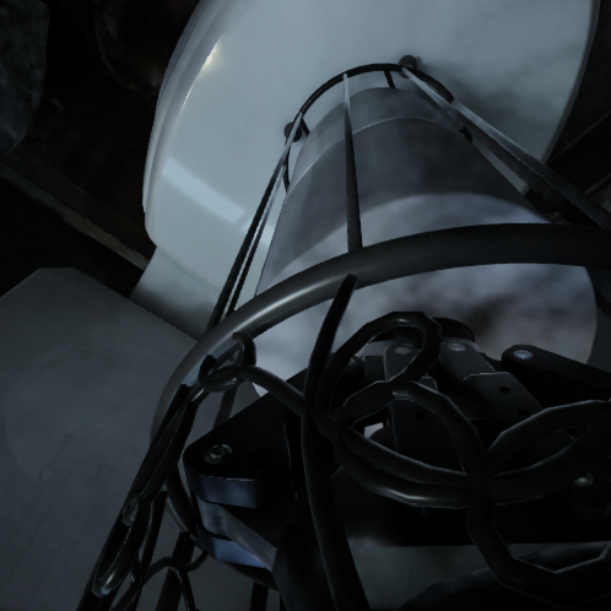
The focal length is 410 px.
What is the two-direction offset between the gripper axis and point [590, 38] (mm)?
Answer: right by 183 mm; up by 149 mm
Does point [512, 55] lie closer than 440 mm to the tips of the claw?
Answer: yes
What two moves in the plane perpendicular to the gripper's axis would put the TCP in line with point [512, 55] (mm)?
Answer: right by 120 mm; up by 137 mm
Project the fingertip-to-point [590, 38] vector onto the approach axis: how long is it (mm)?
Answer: approx. 233 mm
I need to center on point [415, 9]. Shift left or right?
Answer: right
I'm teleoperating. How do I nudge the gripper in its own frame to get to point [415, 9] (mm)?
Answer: right by 38 mm; up by 166 mm; forward by 226 mm
